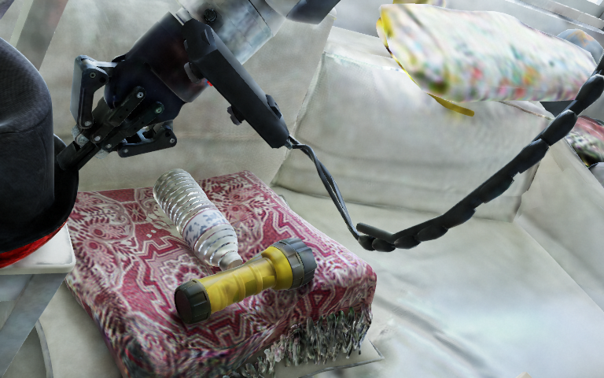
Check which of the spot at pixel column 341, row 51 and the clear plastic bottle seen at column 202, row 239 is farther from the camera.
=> the spot at pixel column 341, row 51
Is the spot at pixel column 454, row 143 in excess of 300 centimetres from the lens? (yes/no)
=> no
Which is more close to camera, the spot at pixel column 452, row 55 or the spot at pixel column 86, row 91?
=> the spot at pixel column 86, row 91
